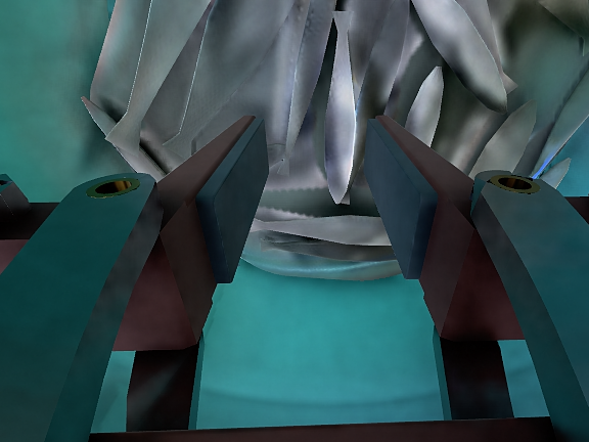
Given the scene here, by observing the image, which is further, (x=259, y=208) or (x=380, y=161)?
(x=259, y=208)

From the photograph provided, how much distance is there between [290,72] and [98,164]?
0.094 meters

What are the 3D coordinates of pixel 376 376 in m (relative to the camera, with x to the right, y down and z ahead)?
(0.041, 0.075, 0.140)

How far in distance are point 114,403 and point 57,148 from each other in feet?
0.330

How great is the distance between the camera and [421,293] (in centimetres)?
15.8

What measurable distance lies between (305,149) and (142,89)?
63mm

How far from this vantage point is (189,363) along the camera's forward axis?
0.049 metres

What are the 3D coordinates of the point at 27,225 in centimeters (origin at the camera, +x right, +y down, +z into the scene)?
(-3.5, 0.1, 4.3)

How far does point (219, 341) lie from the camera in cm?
14.6

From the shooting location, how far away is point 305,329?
15.8 centimetres

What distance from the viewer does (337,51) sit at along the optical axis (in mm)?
98

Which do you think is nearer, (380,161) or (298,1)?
(380,161)

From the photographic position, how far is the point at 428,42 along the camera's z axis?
0.106 m

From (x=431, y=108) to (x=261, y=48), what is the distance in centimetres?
6.7

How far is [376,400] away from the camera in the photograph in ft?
0.441

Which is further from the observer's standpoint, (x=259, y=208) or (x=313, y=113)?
(x=259, y=208)

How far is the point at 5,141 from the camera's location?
0.114 meters
